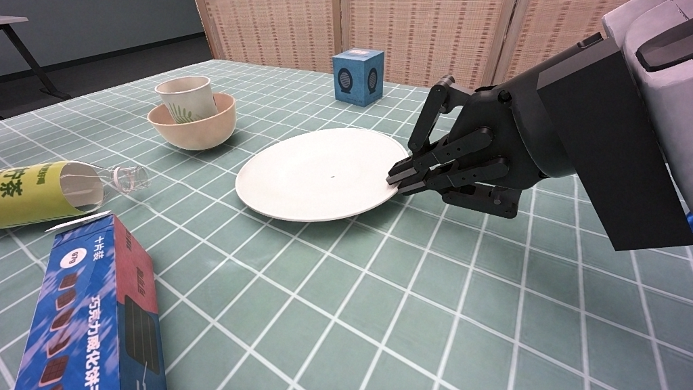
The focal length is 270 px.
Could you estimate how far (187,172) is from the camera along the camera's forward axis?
0.36 m

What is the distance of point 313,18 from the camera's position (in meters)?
0.91

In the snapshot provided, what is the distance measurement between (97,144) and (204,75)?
36.2cm

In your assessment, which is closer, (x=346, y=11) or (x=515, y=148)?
(x=515, y=148)

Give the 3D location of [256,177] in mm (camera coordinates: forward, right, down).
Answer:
(324, -109, -22)

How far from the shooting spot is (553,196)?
292mm

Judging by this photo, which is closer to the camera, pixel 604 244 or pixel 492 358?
pixel 492 358

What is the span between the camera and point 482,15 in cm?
69.0

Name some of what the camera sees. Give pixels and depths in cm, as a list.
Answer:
- beige bowl [206, 135]: 36.5 cm
- white plate [301, 176]: 33.4 cm
- blue box [352, 89]: 49.1 cm
- clear bottle [71, 181]: 27.1 cm

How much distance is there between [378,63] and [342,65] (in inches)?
2.57

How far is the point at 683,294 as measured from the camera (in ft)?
0.67

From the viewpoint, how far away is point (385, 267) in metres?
0.23

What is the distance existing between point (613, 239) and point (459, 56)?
0.79 m

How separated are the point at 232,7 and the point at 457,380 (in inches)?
47.00

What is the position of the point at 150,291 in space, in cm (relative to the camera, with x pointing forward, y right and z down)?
(21.4, -15.6, 7.7)

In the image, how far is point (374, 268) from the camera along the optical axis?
9.16 inches

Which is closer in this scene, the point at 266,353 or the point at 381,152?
the point at 266,353

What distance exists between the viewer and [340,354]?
0.595 feet
